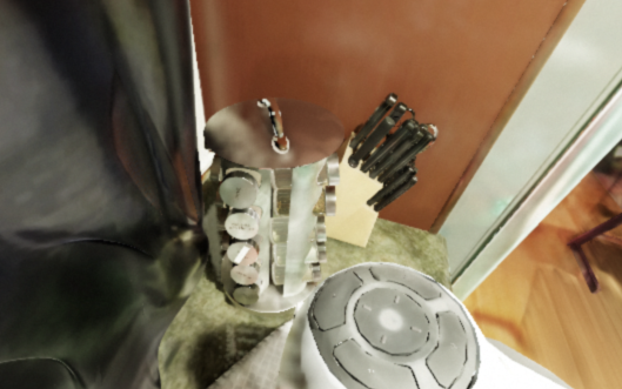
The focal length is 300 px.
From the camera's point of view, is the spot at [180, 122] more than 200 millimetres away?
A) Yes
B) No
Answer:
A
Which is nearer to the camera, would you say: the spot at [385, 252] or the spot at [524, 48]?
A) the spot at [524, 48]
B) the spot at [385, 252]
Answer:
A
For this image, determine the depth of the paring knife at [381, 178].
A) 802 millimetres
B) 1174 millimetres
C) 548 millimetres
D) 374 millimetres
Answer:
C
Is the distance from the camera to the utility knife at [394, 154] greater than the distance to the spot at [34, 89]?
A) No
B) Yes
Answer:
B
